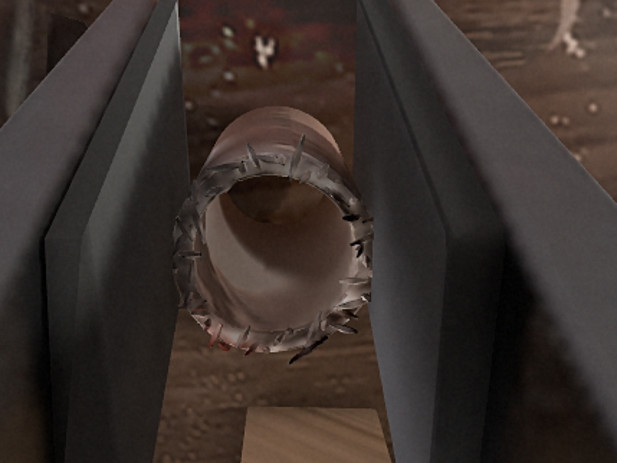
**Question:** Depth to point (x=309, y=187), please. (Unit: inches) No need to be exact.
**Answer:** 5

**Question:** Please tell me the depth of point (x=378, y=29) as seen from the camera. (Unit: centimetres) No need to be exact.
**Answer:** 8

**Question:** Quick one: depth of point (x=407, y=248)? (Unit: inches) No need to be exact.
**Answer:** 2

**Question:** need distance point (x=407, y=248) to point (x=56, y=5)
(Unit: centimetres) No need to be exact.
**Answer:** 9

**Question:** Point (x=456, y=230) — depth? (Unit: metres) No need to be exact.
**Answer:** 0.04

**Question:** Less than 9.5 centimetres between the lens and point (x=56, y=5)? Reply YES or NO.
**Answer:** NO

